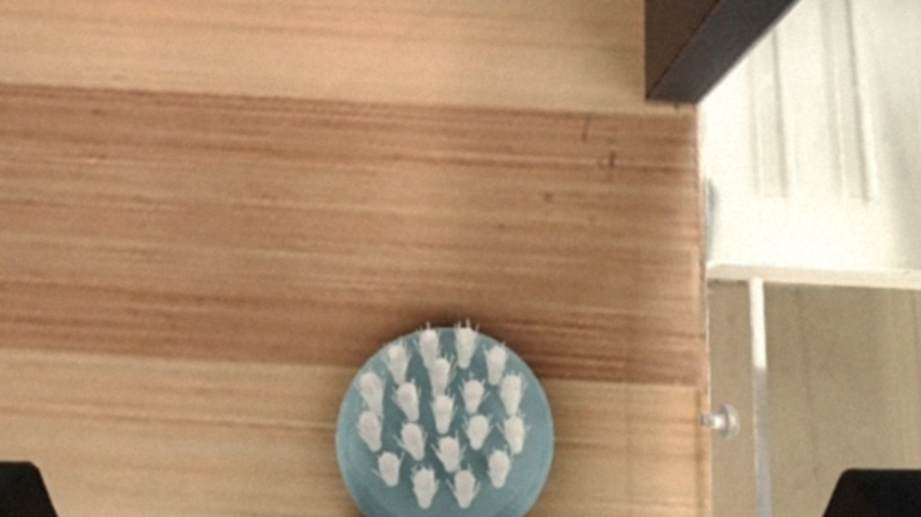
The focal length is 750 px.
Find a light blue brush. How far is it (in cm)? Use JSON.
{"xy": [456, 397], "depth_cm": 14.8}
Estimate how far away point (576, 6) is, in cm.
18.3
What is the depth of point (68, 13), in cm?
18.2
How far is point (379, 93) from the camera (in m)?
0.18
